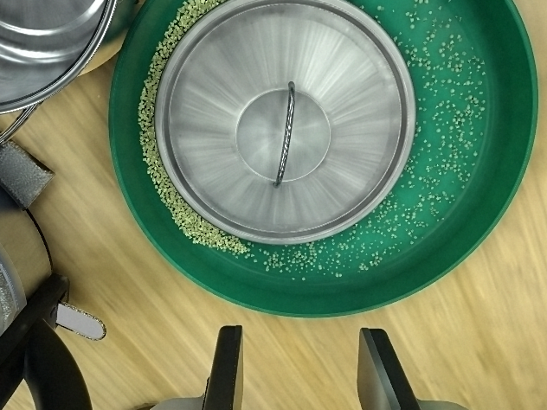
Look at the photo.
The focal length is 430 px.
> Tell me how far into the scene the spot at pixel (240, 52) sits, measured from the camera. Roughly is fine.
19 cm
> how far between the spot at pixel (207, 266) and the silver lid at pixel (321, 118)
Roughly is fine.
10 cm
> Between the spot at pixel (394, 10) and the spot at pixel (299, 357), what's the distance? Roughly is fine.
20 cm
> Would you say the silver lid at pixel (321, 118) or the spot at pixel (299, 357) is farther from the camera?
the spot at pixel (299, 357)
